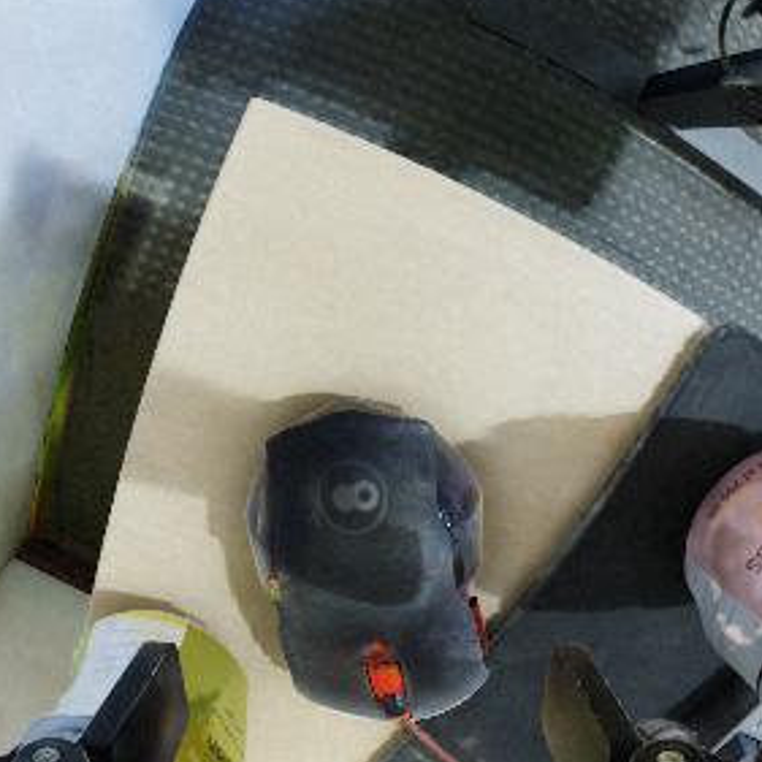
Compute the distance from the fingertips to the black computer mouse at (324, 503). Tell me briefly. That's about 43 mm.
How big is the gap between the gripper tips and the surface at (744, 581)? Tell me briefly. Estimated at 110 mm.
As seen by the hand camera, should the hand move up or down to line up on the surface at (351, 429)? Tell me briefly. In the picture, up.
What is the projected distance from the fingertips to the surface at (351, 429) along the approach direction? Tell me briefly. Close to 39 mm.
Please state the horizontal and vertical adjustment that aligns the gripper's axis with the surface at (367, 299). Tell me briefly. It needs 0 mm to the right and 79 mm up.
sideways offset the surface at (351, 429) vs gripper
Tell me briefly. For the surface at (351, 429): 4 mm to the left.
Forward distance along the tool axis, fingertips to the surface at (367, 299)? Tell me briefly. Looks like 48 mm.
